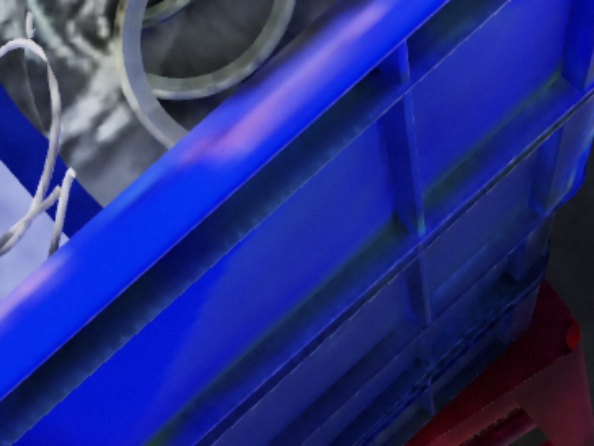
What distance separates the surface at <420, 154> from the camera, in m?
~0.270m.
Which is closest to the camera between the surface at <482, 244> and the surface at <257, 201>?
The surface at <257, 201>.
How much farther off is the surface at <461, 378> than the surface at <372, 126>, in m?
~0.390m.
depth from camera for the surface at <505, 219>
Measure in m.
~0.405m.
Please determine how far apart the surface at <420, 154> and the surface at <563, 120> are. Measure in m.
~0.076m.
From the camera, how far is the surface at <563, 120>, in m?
~0.326m.
